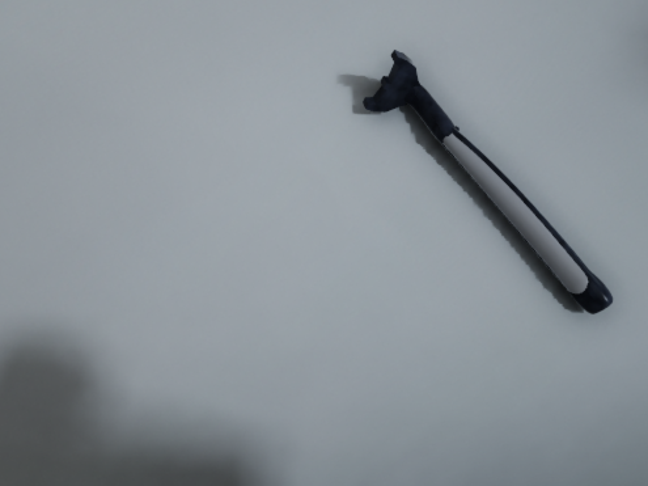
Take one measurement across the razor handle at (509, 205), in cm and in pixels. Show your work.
Physical size ≈ 11.1 cm
Endpoints: (382, 78), (609, 305)
Apparent size = √((609 - 382)² + (305 - 78)²) = 321 px
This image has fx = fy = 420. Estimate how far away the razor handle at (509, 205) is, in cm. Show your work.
Depth = focal length · physical size / apparent size = 420 · 11.1 / 321 = 14.5 cm
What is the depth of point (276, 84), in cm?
16.9
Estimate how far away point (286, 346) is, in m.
0.146
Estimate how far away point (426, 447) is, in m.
0.139
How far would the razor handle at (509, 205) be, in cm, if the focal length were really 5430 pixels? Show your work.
Depth = focal length · physical size / apparent size = 5430 · 11.1 / 321 = 187.8 cm
